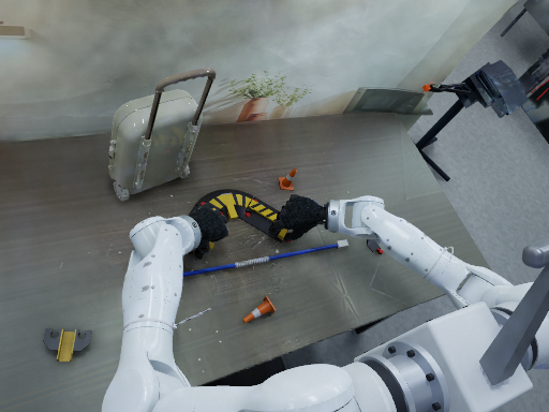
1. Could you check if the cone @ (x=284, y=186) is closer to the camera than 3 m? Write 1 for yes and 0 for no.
1
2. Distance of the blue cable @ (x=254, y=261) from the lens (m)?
Approximately 1.169 m
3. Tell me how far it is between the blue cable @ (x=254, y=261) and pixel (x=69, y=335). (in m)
Approximately 0.456 m
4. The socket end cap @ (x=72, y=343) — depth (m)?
Approximately 0.938 m
